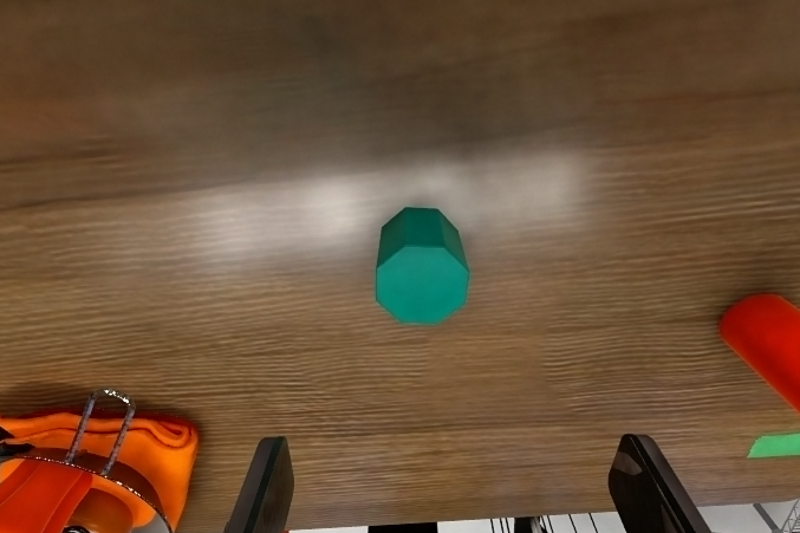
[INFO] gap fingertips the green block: 5.7 centimetres
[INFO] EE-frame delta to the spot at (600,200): right 7.9 centimetres, then up 3.6 centimetres, then forward 9.4 centimetres
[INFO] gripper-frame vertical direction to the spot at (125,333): down
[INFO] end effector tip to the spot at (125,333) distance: 20.0 centimetres
